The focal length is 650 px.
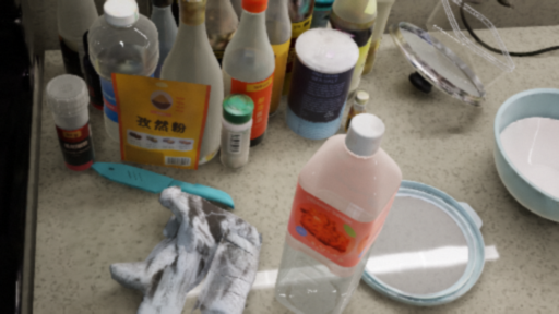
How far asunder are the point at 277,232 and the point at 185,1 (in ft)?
1.04

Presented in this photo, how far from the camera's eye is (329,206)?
60.3cm

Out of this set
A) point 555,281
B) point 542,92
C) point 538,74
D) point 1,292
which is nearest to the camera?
point 1,292

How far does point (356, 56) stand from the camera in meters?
0.88

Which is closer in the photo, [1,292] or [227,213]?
[1,292]

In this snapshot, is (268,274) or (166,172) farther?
(166,172)

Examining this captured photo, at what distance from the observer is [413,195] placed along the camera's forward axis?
909 mm

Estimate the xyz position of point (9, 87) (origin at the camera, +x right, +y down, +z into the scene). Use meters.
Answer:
(-0.360, -0.092, 0.871)

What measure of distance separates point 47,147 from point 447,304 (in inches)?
22.36

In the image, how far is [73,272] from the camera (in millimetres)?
780

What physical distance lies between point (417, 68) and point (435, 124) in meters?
0.11

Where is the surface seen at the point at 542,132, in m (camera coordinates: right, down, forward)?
(0.387, -0.036, 0.963)

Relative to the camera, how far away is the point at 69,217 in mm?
829

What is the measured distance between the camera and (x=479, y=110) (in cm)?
104.1

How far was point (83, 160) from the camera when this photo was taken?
859 mm

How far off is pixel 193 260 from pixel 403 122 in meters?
0.41

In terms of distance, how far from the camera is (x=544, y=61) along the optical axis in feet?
3.74
